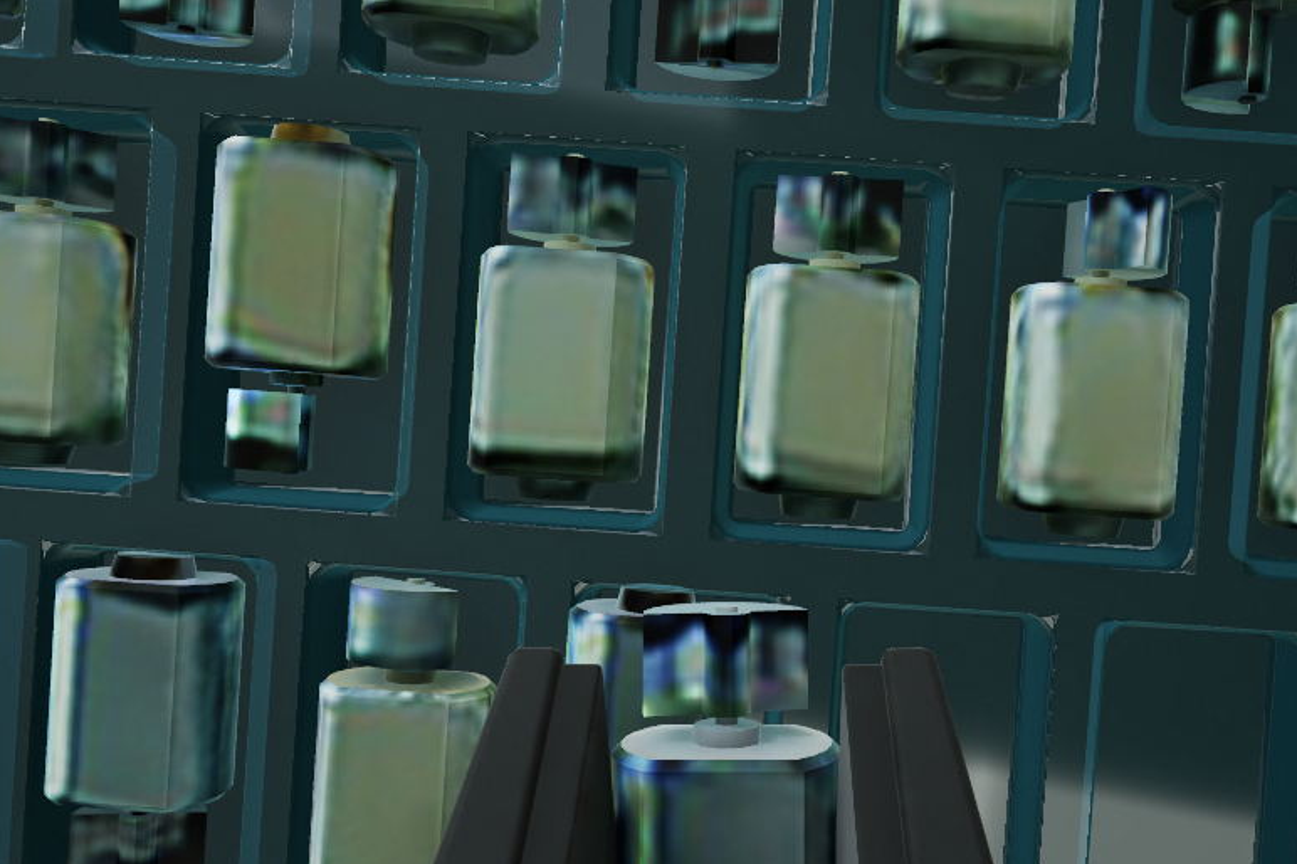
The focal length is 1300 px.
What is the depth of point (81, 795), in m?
0.14
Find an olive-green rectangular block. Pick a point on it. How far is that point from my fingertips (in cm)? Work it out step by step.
Where the fingertips would meet: at (724, 764), depth ≈ 10.7 cm
Olive-green rectangular block: at (278, 296), depth ≈ 14.3 cm
Forward = object depth - fingertip depth = 14.3 - 10.7 = 3.6 cm
Right of the fingertips ≈ -5.0 cm
Down from the fingertips ≈ -4.3 cm
Distance = √(forward² + right² + down²) = √(3.6² + (-5.0)² + (-4.3)²) = 7.5 cm
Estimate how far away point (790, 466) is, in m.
0.14
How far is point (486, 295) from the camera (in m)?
0.14
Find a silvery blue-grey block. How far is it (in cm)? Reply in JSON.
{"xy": [150, 661], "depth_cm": 14.4}
